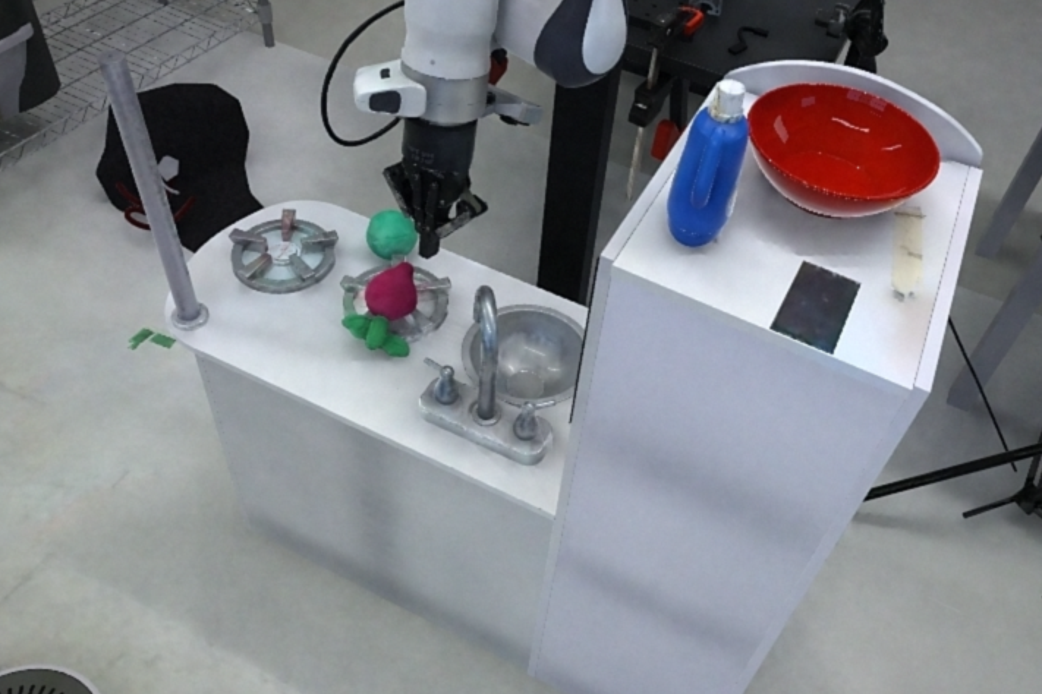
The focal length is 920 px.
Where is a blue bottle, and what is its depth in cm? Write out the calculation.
Pixel: (692, 224)
Opposite edges: (689, 247), (720, 121)
Span in the image = √((720 - 689)² + (247 - 121)²) = 130 px
True span ≈ 10.3 cm
Depth = focal length · true span / span in the image = 920 · 10.3 / 130 = 72.9 cm
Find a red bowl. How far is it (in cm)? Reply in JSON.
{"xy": [878, 142], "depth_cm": 80.6}
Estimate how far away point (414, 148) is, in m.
0.929
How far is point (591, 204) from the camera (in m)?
1.391
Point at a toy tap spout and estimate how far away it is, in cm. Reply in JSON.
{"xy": [487, 337], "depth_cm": 94.7}
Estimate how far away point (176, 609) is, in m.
1.307
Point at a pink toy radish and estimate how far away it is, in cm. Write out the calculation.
Pixel: (399, 295)
Opposite edges: (373, 349), (386, 269)
Span in the image = √((386 - 373)² + (349 - 269)²) = 81 px
True span ≈ 9.7 cm
Depth = focal length · true span / span in the image = 920 · 9.7 / 81 = 110.2 cm
